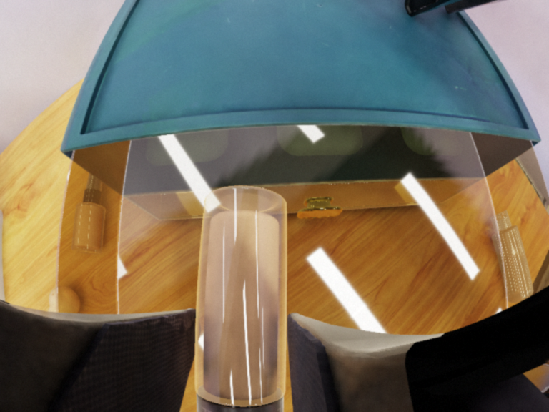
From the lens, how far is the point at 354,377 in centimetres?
2.1

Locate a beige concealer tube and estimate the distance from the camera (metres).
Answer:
[224,305], 0.074 metres

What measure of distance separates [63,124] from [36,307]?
274 mm

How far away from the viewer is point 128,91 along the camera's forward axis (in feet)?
0.429

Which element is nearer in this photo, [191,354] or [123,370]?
[123,370]

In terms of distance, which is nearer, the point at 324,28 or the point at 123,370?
the point at 123,370

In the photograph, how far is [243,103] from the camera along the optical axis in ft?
0.418

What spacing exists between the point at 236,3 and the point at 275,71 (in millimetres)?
84

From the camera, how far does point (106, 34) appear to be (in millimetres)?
145

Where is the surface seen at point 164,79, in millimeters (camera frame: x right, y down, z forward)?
(-63, -73, 133)

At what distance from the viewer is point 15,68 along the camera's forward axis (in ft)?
0.753

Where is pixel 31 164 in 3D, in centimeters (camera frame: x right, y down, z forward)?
(-38.0, -6.6, 29.4)

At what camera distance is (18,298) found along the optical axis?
0.235m

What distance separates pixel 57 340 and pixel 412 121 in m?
0.155

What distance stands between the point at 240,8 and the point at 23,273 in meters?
0.409

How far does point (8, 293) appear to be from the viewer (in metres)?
0.235

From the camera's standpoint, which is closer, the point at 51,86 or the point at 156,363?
the point at 156,363

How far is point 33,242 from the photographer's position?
25.9cm
